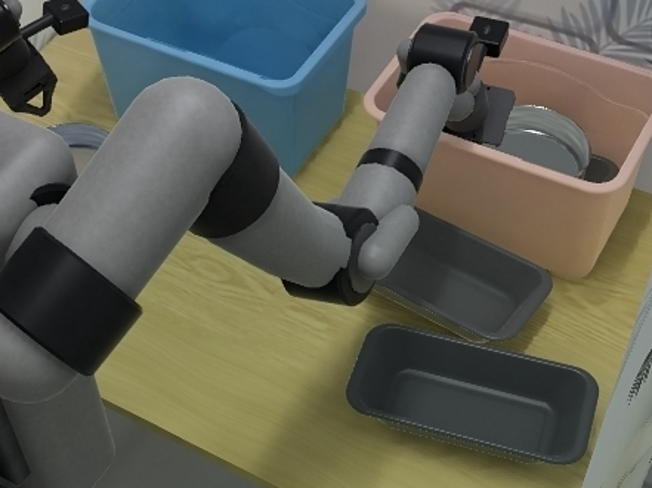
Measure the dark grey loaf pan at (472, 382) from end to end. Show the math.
Physical size ≈ 25.7 cm
Opposite edges: (353, 365), (592, 425)
Size in the image = √((592 − 353)² + (425 − 365)²) = 246 px
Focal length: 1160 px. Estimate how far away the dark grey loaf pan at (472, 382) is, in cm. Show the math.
Distance from the camera = focal length × physical size ÷ size in the image = 1160 × 25.7 ÷ 246 = 121.2 cm
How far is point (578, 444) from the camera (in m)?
1.19
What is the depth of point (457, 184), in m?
1.36
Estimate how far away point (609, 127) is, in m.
1.42
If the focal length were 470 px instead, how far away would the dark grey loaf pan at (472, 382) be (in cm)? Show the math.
Distance from the camera = focal length × physical size ÷ size in the image = 470 × 25.7 ÷ 246 = 49.1 cm
